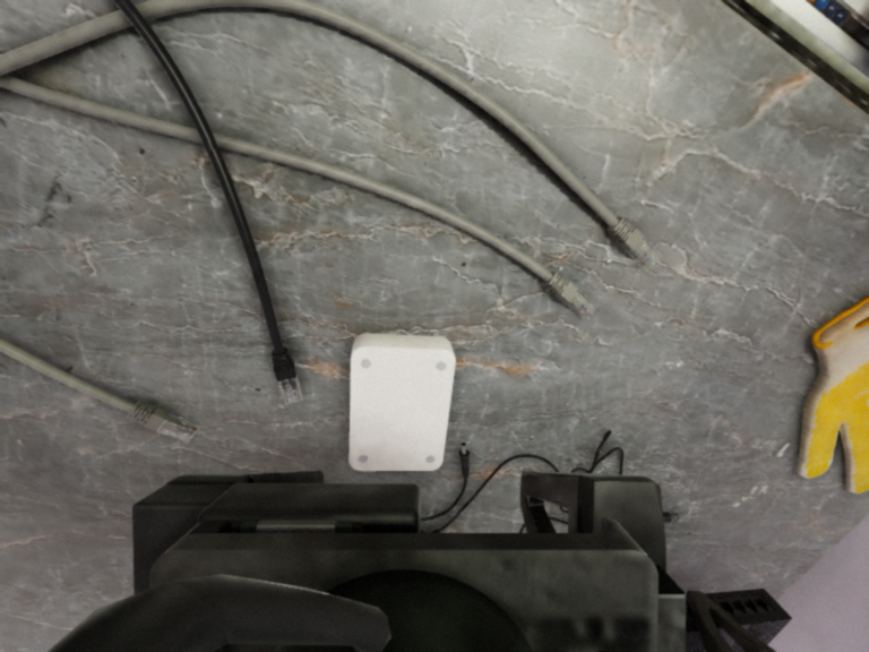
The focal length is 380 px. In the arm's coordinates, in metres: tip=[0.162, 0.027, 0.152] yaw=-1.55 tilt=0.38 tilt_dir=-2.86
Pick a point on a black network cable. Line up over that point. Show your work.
Black network cable: pixel (290, 387)
Spot straight below the gripper: (411, 386)
Gap right in the image ≈ -0.082 m
Gap up in the image ≈ -0.001 m
Image right, in the arm's axes = (cos(yaw), sin(yaw)) = (cos(-1.55), sin(-1.55)) = (0.021, -1.000)
Image up, in the arm's axes = (-sin(yaw), cos(yaw)) = (1.000, 0.021)
Move = gap right × image right + gap up × image up = -0.082 × (0.021, -1.000) + (-0.001) × (1.000, 0.021) = (-0.003, 0.082) m
Target = tip + move = (0.162, 0.027) + (-0.003, 0.082) = (0.159, 0.109) m
Distance to move = √((-0.003)² + 0.082²) = 0.082 m
Lined up before moving (within 0.02 m)? 0.082 ≥ 0.02, so no
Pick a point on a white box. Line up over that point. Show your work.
White box: pixel (392, 418)
Spot straight below the gripper: (411, 386)
Gap right in the image ≈ -0.015 m
Gap up in the image ≈ -0.025 m
Image right, in the arm's axes = (cos(yaw), sin(yaw)) = (cos(-1.55), sin(-1.55)) = (0.021, -1.000)
Image up, in the arm's axes = (-sin(yaw), cos(yaw)) = (1.000, 0.021)
Move = gap right × image right + gap up × image up = -0.015 × (0.021, -1.000) + (-0.025) × (1.000, 0.021) = (-0.025, 0.014) m
Target = tip + move = (0.162, 0.027) + (-0.025, 0.014) = (0.137, 0.041) m
Distance to move = √((-0.025)² + 0.014²) = 0.029 m
Lined up before moving (within 0.02 m)? 0.029 ≥ 0.02, so no
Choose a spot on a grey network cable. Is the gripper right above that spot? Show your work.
Grey network cable: pixel (157, 8)
Spot straight below the gripper: (411, 386)
Gap right in the image ≈ -0.116 m
Gap up in the image ≈ 0.206 m
Image right, in the arm's axes = (cos(yaw), sin(yaw)) = (cos(-1.55), sin(-1.55)) = (0.021, -1.000)
Image up, in the arm's axes = (-sin(yaw), cos(yaw)) = (1.000, 0.021)
Move = gap right × image right + gap up × image up = -0.116 × (0.021, -1.000) + 0.206 × (1.000, 0.021) = (0.204, 0.120) m
Target = tip + move = (0.162, 0.027) + (0.204, 0.120) = (0.366, 0.147) m
Distance to move = √(0.204² + 0.120²) = 0.237 m
Lined up (within 0.02 m)? 0.237 ≥ 0.02, so no
